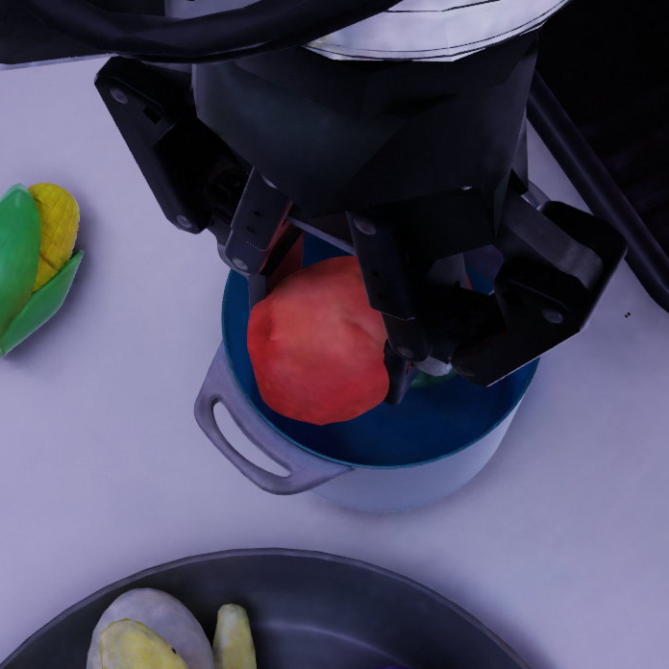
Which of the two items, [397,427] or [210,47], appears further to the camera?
[397,427]

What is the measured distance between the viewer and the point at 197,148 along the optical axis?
0.342 meters

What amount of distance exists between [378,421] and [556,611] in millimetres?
101

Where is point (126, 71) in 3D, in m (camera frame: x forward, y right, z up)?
(0.300, -0.051, 0.065)

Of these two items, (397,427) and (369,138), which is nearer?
(369,138)

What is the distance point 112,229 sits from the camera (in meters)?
0.528

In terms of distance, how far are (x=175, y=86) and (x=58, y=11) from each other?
14.0cm

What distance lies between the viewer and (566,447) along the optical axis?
0.487 meters

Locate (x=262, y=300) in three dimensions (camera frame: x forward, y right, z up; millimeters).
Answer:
(360, -21, 10)

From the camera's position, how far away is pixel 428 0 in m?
0.187

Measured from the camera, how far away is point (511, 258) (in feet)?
0.934

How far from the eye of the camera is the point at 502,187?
0.893 feet

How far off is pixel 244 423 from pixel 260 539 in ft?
0.278

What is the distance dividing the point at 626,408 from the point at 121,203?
0.765 ft

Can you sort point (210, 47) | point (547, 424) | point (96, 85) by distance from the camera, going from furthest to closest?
point (547, 424)
point (96, 85)
point (210, 47)

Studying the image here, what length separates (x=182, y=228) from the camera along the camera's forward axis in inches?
13.54

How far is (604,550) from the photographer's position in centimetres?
47.1
